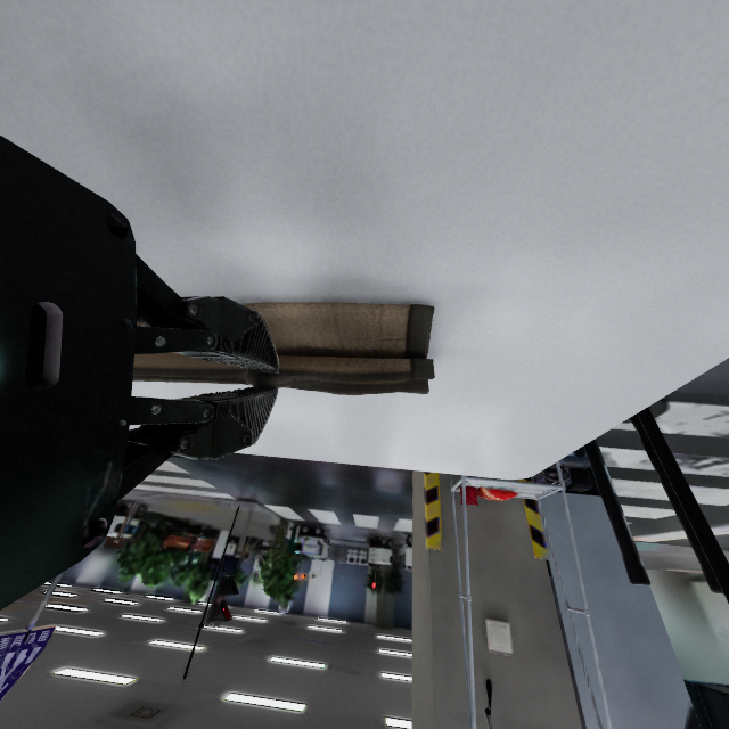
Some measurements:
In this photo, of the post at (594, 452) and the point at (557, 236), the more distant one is the post at (594, 452).
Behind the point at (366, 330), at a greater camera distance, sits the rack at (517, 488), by 148.4 cm.
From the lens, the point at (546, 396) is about 29.4 cm away.
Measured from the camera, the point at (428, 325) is 21.8 cm away.
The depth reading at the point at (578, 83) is 11.4 cm.
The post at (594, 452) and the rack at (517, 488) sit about 44.2 cm from each other.
